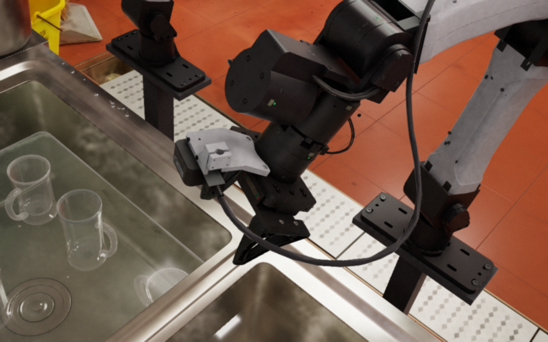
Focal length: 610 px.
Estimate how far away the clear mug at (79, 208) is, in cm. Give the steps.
Real size ~ 7.3 cm
Endpoints: (56, 208), (101, 208)
Size in pixels = 101 - 56 = 45 px
Distance from the camera = focal length * real size / size in pixels = 610 * 7.3 / 45 = 99.0 cm
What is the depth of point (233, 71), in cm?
52.6
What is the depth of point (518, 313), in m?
1.845
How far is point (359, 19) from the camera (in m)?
0.530
